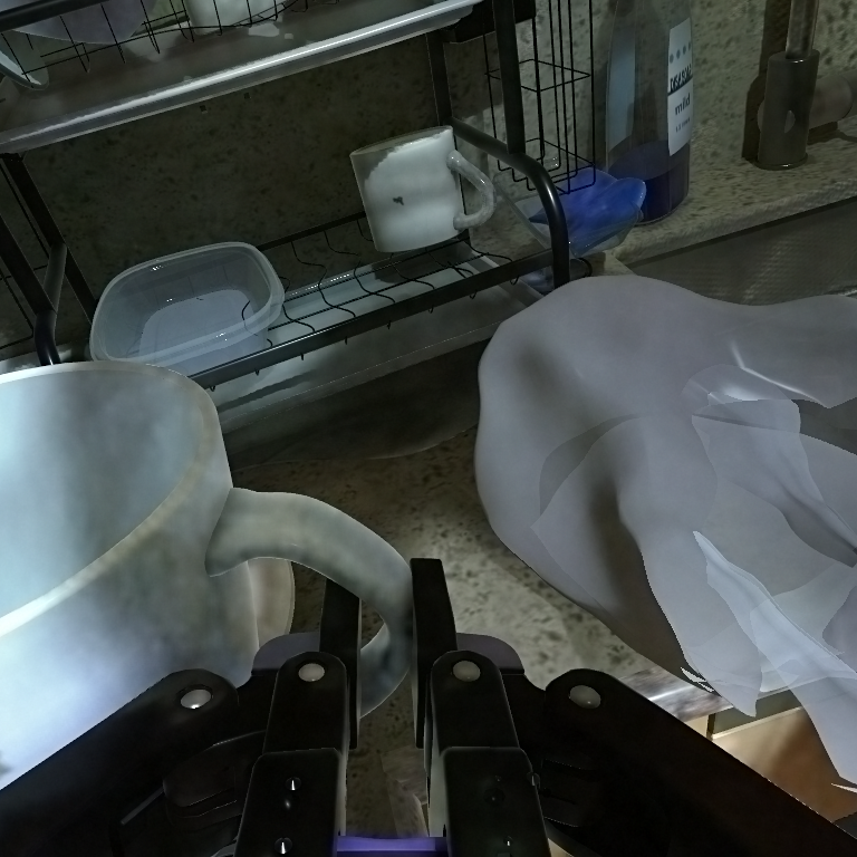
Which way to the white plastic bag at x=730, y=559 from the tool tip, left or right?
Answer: Right.
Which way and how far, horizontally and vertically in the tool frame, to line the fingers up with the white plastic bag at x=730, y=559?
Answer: Right by 20.2 centimetres and down by 11.1 centimetres.
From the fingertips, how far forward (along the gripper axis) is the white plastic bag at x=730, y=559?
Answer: Approx. 21.7 centimetres.
